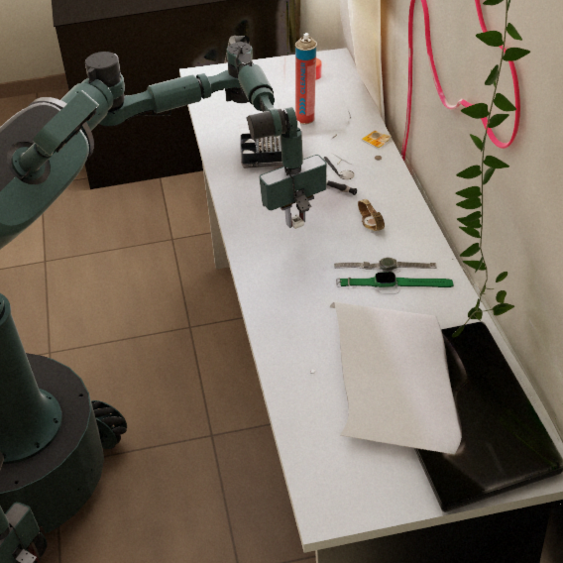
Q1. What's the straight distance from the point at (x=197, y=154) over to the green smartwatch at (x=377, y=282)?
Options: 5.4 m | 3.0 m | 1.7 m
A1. 1.7 m

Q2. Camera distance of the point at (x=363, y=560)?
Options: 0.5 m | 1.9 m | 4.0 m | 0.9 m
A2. 1.9 m

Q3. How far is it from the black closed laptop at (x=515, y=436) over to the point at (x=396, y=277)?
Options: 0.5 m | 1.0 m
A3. 0.5 m

